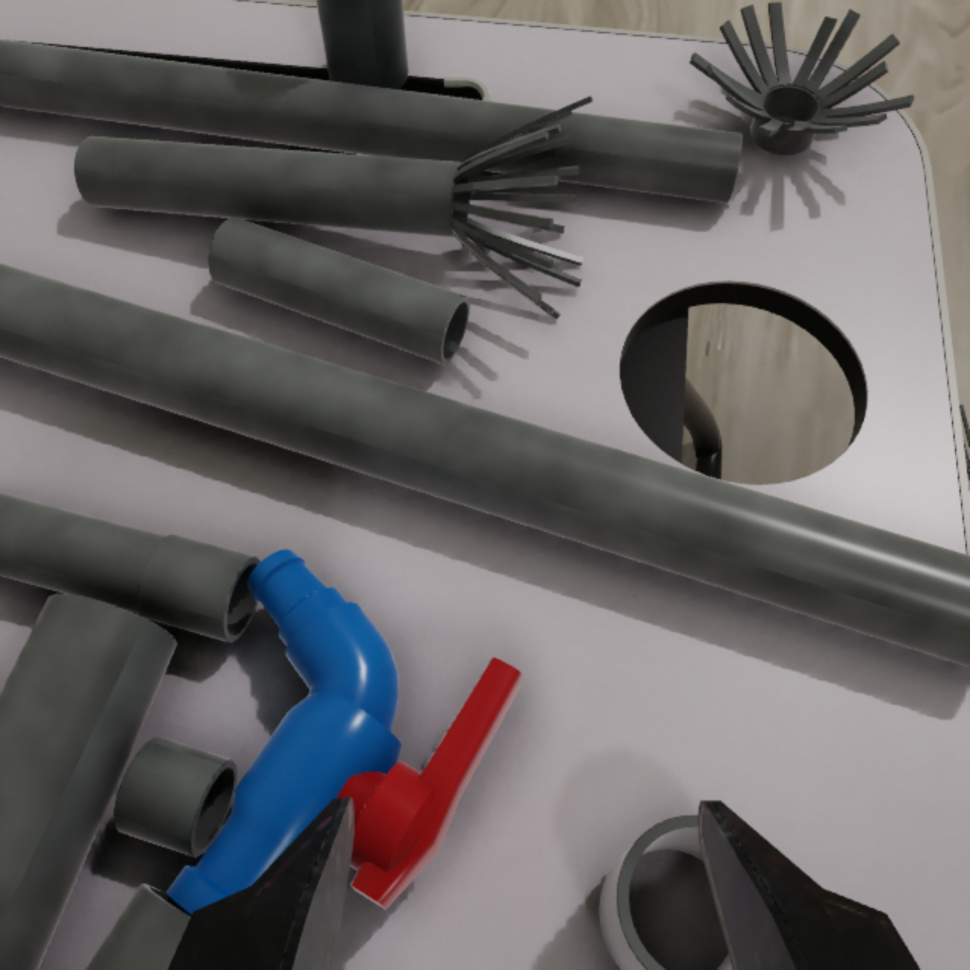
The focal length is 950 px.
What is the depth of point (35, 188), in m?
0.322
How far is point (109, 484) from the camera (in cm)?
26.8
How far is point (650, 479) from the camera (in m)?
0.238
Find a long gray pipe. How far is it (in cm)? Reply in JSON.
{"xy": [516, 456], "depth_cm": 24.2}
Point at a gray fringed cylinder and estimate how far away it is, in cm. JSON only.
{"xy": [353, 199], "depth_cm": 28.2}
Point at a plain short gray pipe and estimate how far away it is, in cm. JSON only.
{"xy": [287, 279], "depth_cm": 28.0}
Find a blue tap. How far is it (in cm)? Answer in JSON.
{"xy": [359, 661], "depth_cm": 21.8}
